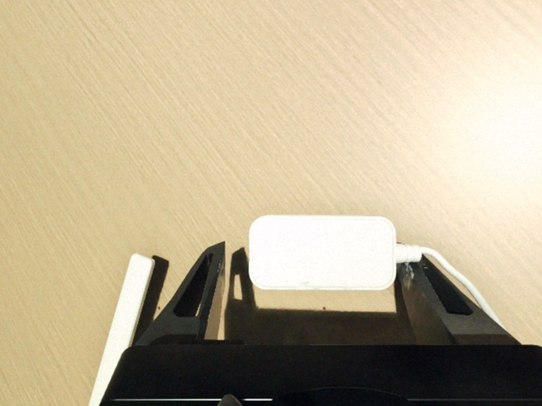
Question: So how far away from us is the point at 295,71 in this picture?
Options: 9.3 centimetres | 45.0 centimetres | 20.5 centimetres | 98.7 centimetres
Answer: 20.5 centimetres

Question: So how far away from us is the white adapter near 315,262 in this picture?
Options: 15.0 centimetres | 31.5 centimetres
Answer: 15.0 centimetres

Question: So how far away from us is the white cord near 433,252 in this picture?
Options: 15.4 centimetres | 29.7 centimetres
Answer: 15.4 centimetres

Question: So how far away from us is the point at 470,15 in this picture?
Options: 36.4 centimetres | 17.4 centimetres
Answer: 17.4 centimetres

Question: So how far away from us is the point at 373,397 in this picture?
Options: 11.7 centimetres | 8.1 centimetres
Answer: 8.1 centimetres

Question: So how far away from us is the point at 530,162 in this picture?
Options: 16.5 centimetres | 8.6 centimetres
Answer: 16.5 centimetres

